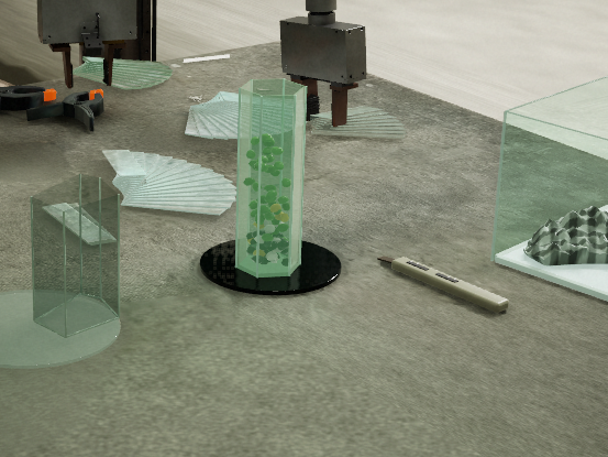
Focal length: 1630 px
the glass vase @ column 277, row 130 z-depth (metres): 1.9
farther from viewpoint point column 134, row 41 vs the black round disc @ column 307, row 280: point column 134, row 41
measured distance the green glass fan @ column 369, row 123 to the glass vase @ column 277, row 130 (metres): 0.7
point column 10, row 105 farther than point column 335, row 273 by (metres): 0.6
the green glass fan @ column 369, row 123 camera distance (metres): 2.6
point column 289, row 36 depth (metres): 2.5
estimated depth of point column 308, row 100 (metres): 2.5
